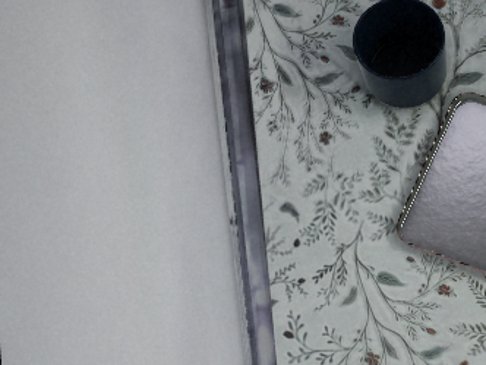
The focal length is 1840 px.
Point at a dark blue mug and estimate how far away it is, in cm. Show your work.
Position in the image: (400, 44)
Edge pixels: (354, 54), (446, 54)
Size in pixels = 446 − 354 = 92 px
Physical size ≈ 9.7 cm
Distance = focal length × physical size / size in pixels = 1840 × 9.7 / 92 = 194.0 cm
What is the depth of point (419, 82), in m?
1.947
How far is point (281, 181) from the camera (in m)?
2.002
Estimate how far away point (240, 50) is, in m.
2.073
